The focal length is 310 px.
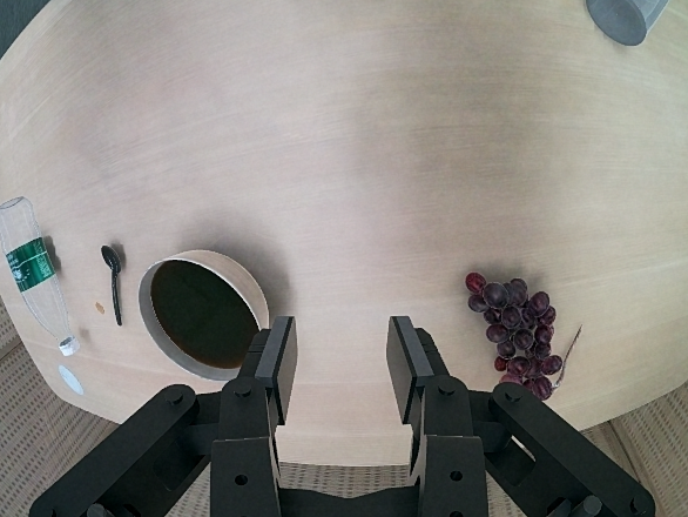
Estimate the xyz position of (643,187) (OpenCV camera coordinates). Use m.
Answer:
(0.282, -0.063, 0.183)

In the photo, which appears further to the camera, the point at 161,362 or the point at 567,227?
the point at 161,362

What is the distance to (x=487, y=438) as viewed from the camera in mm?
69

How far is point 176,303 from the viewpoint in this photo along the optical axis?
0.23 metres

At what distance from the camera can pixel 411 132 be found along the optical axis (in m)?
0.20

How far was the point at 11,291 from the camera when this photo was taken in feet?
1.14

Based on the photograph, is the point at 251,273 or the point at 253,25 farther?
the point at 251,273

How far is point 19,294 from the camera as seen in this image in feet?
1.12

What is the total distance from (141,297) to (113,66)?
0.22 meters

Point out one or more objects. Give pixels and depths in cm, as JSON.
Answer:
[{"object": "clear bottle", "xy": [27, 254], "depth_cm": 23.6}, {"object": "blue-grey bottle", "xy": [597, 21], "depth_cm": 13.2}, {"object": "black spoon", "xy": [112, 262], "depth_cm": 27.0}]

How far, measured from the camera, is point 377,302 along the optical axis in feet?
0.83

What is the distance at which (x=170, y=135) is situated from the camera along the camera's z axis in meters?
0.21

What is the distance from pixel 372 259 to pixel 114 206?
0.26 metres

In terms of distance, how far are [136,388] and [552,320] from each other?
526mm

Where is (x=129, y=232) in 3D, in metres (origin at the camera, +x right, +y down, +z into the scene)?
(-0.216, -0.025, 0.255)

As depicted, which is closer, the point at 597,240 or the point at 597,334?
the point at 597,240

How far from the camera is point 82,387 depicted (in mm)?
404

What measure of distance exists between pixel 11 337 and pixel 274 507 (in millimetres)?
1325
